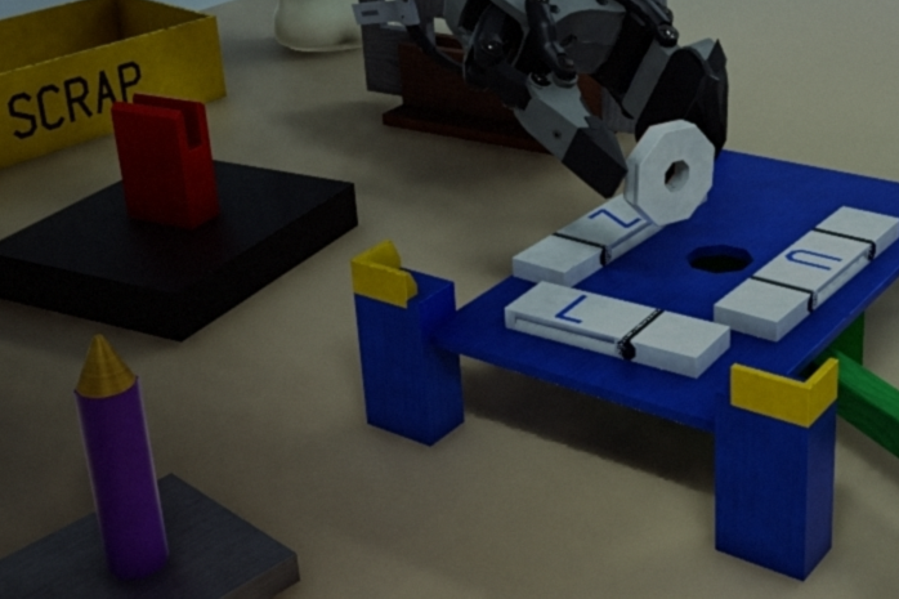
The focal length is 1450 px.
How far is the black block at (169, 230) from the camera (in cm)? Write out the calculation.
Real size ≈ 12.4 cm
Edges: (145, 333), (201, 103)
Size in pixels = √((201 - 145)² + (333 - 103)²) = 237 px
Distance from the camera = focal length · real size / size in pixels = 1450 · 12.4 / 237 = 75.9 cm
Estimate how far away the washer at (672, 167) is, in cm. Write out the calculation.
Real size ≈ 4.1 cm
Edges: (638, 214), (699, 130)
Size in pixels = √((699 - 638)² + (214 - 130)²) = 104 px
Distance from the camera = focal length · real size / size in pixels = 1450 · 4.1 / 104 = 57.2 cm
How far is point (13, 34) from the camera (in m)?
1.050
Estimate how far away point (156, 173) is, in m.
0.752
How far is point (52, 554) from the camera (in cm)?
52.0
